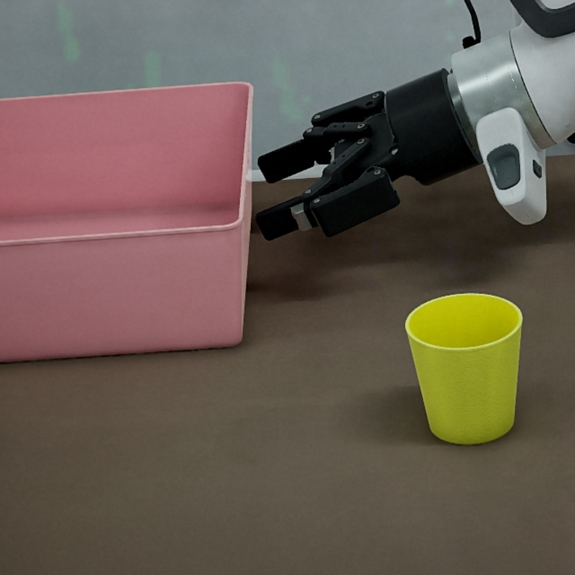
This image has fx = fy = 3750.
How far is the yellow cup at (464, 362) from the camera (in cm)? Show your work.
Real span ~ 10.3 cm
Edge pixels: (464, 294), (464, 444)
Apparent span = 444 - 294 = 150 px
Distance = focal length * real span / apparent span = 3750 * 10.3 / 150 = 257.5 cm
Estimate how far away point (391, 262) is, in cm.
274.3
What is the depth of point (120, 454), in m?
2.531
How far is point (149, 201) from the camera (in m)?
2.839
